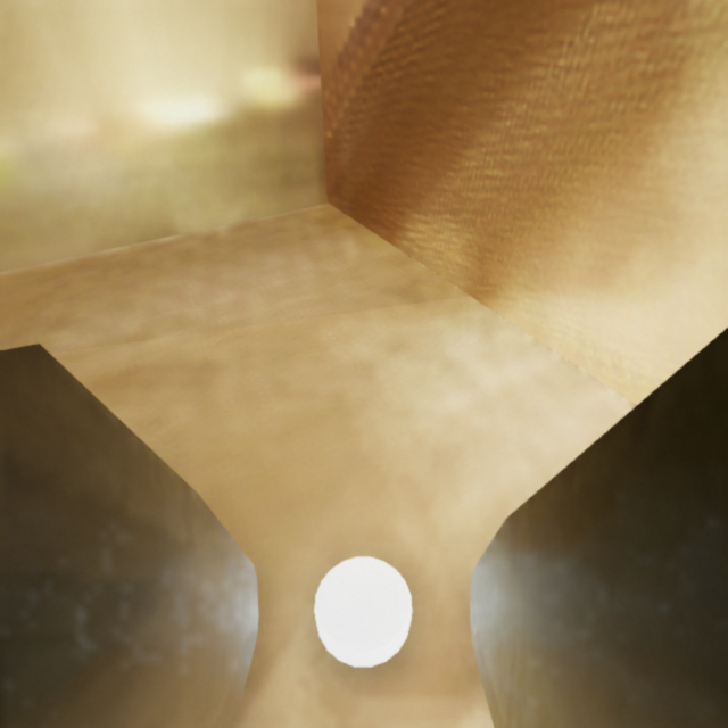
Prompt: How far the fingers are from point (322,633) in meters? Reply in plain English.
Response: My estimate: 0.024 m.

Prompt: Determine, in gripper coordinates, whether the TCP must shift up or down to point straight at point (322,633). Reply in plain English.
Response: Go down.

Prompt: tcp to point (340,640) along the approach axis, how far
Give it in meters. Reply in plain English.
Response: 0.007 m.

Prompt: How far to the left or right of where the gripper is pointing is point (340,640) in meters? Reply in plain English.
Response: Something like 0.003 m to the left.

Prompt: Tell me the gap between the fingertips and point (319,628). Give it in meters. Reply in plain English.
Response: approx 0.024 m

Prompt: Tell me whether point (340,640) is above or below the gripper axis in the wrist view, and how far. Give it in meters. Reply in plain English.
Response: Around 0.020 m down, I think.

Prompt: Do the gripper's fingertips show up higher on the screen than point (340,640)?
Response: Yes.

